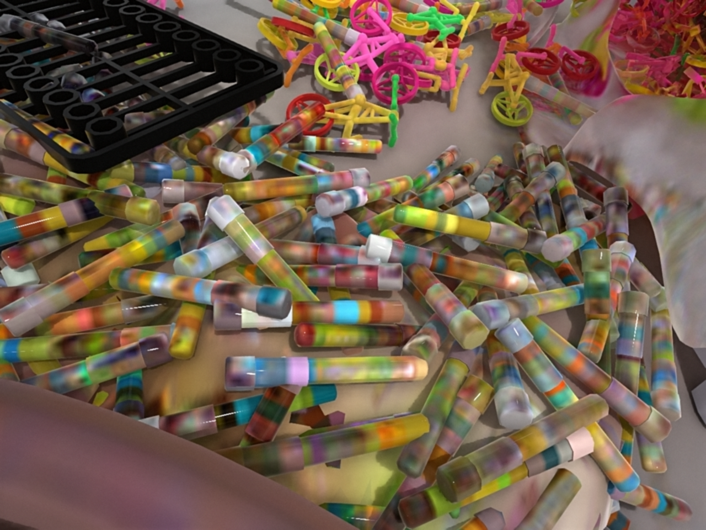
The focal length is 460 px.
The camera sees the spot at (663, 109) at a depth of 22.4 cm.
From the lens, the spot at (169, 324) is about 15.4 cm away.
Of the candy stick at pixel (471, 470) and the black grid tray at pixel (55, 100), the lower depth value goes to the candy stick.
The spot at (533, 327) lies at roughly 15.6 cm from the camera.
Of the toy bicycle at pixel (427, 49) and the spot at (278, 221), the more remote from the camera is the toy bicycle at pixel (427, 49).
